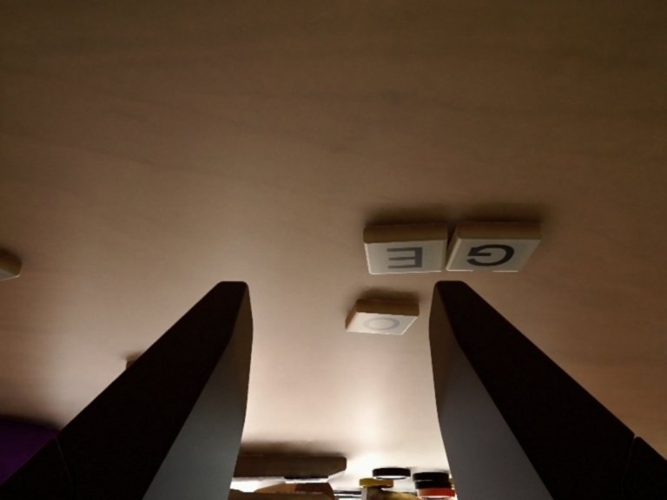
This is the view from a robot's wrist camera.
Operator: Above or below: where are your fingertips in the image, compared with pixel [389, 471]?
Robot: above
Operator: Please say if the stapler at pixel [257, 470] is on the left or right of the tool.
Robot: left
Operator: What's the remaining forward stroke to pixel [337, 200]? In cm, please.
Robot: 4.2
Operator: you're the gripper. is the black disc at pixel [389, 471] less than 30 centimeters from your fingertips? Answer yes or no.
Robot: no
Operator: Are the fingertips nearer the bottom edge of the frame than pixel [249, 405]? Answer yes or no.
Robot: no
